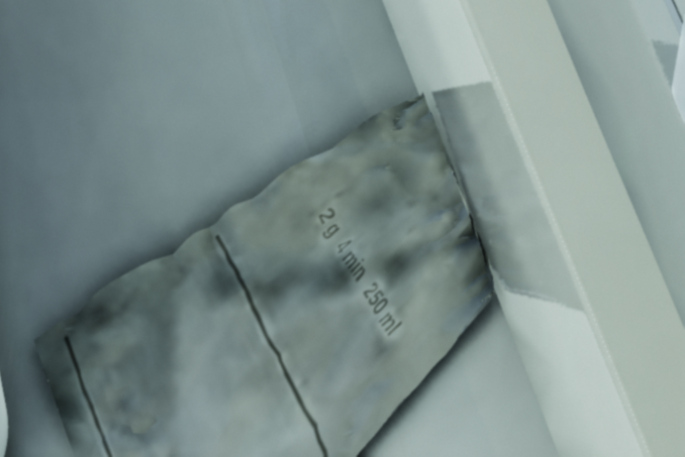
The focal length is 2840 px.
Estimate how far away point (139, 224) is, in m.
0.817
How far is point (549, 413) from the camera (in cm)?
77.5
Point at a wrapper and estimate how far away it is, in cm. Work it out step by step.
Position in the image: (399, 276)
Opposite edges: (215, 223), (360, 451)
Apparent span = sqrt((360 - 215)^2 + (451 - 223)^2) = 270 px
Real span: about 7.9 cm
Depth = focal length * real span / apparent span = 2840 * 7.9 / 270 = 83.1 cm
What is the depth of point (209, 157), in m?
0.826
